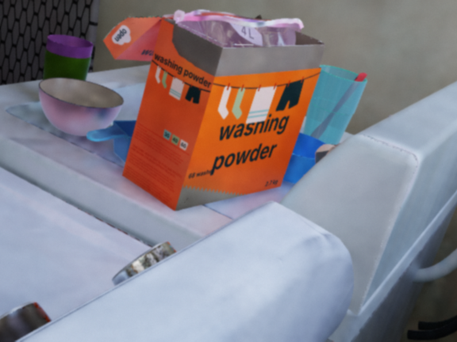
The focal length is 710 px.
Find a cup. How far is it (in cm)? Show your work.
Location: (72, 51)
Endpoints: (46, 42), (91, 50)
Apparent span = √((91 - 46)² + (50 - 42)²) = 46 px
True span ≈ 6.9 cm
Depth = focal length · true span / apparent span = 710 · 6.9 / 46 = 106.5 cm
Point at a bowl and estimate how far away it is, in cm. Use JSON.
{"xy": [92, 104], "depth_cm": 109.0}
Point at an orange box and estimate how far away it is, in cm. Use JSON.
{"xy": [213, 115], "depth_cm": 84.6}
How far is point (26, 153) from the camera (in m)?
0.949
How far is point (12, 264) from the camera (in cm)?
69.2
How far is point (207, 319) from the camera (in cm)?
39.2
